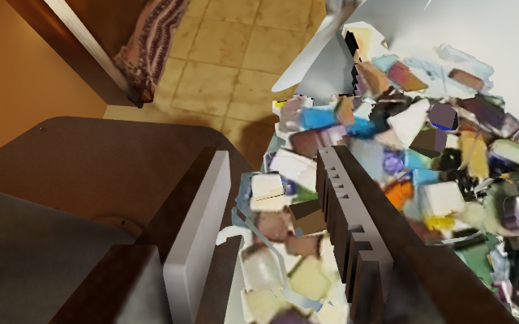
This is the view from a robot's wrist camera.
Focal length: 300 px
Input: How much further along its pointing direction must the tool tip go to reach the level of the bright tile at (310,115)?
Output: 4.8 cm.
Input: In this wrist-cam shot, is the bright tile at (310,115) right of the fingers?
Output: Yep.
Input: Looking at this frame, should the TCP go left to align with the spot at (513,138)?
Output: Nope.
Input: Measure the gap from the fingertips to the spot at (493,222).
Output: 8.4 cm.
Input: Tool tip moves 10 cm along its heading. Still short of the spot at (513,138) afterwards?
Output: Nope.
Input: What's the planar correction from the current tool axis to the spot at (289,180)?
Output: Right: 0.6 cm, down: 1.8 cm.
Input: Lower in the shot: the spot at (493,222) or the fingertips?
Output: The spot at (493,222).
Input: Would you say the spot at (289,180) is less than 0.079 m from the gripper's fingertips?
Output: Yep.
